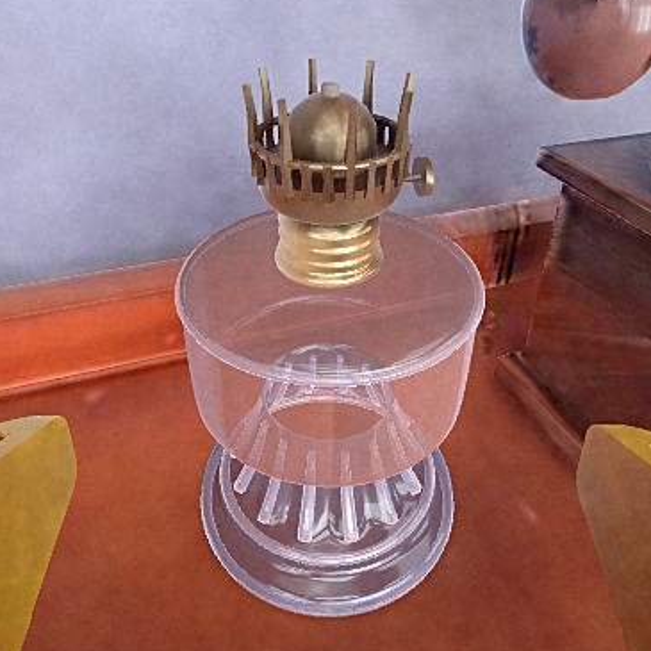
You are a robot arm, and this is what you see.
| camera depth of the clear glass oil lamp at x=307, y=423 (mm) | 113 |
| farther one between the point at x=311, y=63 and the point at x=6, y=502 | point at x=311, y=63 |
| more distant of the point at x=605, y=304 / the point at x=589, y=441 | point at x=605, y=304 |
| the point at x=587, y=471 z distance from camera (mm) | 99 |
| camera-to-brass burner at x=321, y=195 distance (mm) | 103 |
